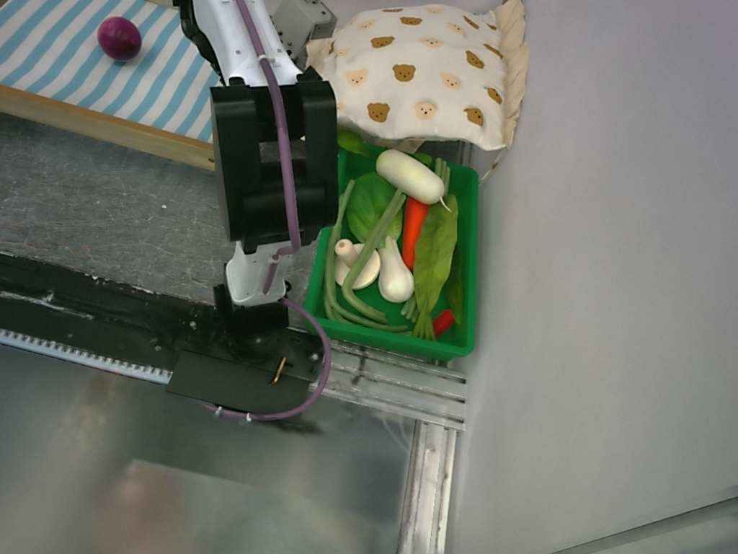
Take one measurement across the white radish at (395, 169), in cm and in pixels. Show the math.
Physical size ≈ 5.2 cm
Edge pixels: (388, 181), (405, 153)
Apparent size = √((405 - 388)² + (181 - 153)²) = 33 px
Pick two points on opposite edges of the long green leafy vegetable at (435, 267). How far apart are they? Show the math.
Physical size ≈ 7.4 cm
Edge pixels: (413, 267), (461, 269)
Apparent size = √((461 - 413)² + (269 - 267)²) = 48 px
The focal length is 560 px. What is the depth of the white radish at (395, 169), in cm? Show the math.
Distance = focal length · physical size / apparent size = 560 · 5.2 / 33 = 88.2 cm
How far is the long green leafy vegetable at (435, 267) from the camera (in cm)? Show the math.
Distance = focal length · physical size / apparent size = 560 · 7.4 / 48 = 86.3 cm
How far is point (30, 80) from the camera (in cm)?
87.4
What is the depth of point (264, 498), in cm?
68.7
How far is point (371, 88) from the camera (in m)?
0.933
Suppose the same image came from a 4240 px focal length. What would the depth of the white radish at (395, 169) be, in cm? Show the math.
Distance = focal length · physical size / apparent size = 4240 · 5.2 / 33 = 668.1 cm
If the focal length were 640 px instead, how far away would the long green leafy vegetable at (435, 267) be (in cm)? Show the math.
Distance = focal length · physical size / apparent size = 640 · 7.4 / 48 = 98.7 cm
